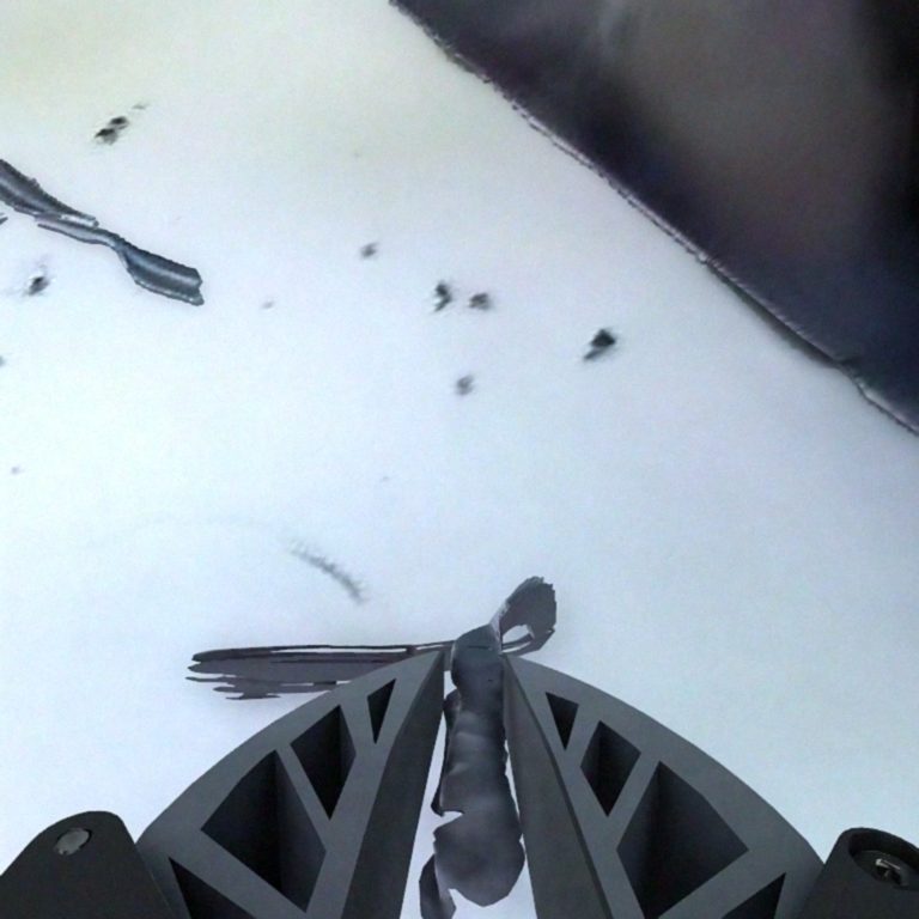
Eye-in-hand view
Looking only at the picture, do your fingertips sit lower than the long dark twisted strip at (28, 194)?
Yes.

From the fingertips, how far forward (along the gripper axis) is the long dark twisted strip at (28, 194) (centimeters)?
Looks like 20.2 cm.

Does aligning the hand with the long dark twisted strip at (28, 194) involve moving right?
No.

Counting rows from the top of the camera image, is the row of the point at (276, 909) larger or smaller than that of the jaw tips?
The row number is larger for the point at (276, 909).

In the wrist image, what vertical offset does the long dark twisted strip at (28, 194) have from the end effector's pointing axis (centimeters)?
Target offset 13.2 cm up.

